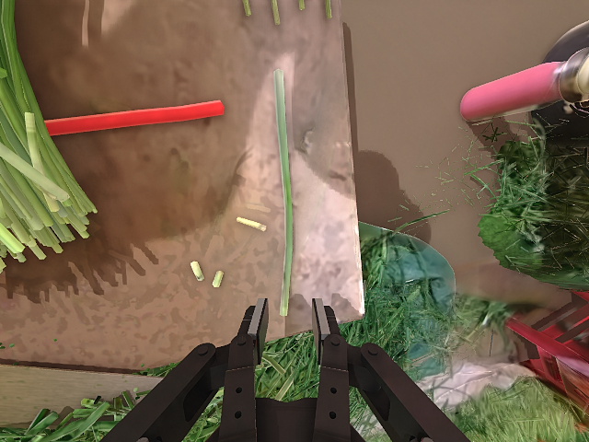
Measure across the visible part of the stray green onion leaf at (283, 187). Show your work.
Physical size ≈ 22.4 cm
Edges: (280, 70), (287, 309)
Apparent size = √((287 − 280)² + (309 − 70)²) = 239 px
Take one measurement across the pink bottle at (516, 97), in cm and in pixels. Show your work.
Physical size ≈ 7.5 cm
Edges: (509, 75), (522, 112)
Apparent size = √((522 − 509)² + (112 − 75)²) = 39 px
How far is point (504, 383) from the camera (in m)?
0.742
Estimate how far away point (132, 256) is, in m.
0.202
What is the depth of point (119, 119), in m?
0.172
